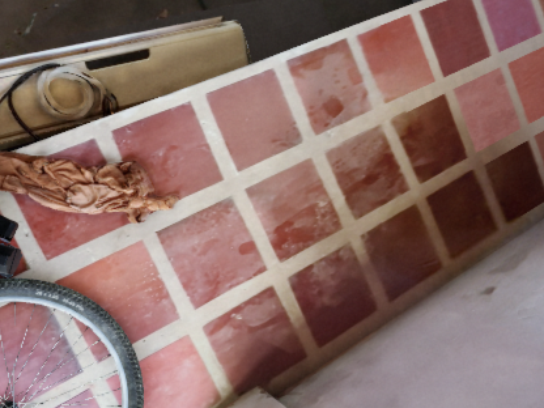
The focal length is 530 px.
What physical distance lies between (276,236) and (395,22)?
0.841m

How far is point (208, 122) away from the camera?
1.548 meters

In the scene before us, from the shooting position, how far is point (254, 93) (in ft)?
5.269

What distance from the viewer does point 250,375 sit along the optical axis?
1557mm

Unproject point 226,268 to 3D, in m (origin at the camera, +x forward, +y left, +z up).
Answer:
(1.547, 0.130, -0.188)

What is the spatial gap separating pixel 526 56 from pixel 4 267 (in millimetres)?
1911

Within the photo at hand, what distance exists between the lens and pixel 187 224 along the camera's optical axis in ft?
4.957

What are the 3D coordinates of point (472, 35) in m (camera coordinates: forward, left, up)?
(1.935, -0.729, 0.609)

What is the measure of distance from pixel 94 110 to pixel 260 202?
0.607 metres

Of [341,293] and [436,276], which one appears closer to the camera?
[341,293]

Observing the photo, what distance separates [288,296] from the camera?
1.615 meters

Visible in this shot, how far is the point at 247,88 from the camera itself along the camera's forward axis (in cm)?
159.9

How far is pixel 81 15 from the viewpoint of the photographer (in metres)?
2.514

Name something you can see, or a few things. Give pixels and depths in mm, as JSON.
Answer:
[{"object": "coiled whitish hose", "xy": [46, 81], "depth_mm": 1614}, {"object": "orange brown rag", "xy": [43, 171], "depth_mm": 1365}]

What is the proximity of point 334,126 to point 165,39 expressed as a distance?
0.640m

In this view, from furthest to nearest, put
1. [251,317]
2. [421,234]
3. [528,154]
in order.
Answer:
[528,154] → [421,234] → [251,317]

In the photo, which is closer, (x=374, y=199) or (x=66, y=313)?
(x=66, y=313)

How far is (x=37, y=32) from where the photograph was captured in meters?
2.439
